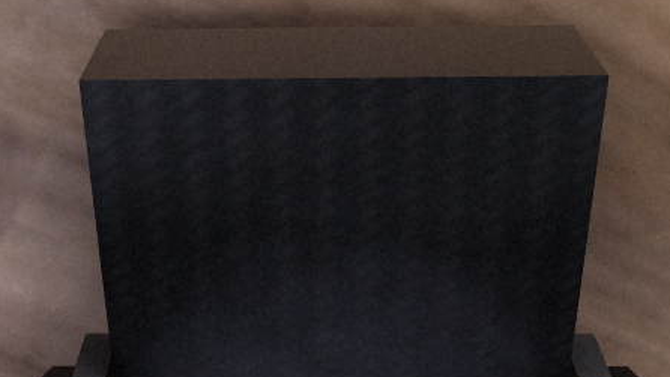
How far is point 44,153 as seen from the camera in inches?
7.61

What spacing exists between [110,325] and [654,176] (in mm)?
109

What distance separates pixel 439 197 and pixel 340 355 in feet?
0.095

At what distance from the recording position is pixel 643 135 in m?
0.193

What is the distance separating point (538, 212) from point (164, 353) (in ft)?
0.187

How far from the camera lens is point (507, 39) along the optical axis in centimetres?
14.1

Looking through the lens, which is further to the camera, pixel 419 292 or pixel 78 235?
pixel 78 235

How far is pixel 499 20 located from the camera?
0.182 metres

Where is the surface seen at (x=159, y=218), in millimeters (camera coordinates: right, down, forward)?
(-24, 4, 137)

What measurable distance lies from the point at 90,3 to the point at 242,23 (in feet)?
0.089

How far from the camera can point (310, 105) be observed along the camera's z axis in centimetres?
13.0

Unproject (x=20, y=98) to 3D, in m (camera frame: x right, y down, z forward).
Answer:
(-0.058, -0.017, 0.188)

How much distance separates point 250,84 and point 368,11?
0.058 m

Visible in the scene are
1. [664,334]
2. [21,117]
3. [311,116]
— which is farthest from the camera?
[664,334]

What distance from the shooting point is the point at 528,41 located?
140mm

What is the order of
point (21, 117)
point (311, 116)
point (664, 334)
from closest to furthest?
point (311, 116) → point (21, 117) → point (664, 334)

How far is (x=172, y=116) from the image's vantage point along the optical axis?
130 mm

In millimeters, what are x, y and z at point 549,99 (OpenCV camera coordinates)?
(27, -11, 130)

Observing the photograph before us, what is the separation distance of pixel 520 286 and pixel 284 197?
0.117 ft

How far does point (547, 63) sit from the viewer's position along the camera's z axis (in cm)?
13.3

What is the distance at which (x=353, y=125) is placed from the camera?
0.131 metres

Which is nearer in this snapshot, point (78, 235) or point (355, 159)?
point (355, 159)
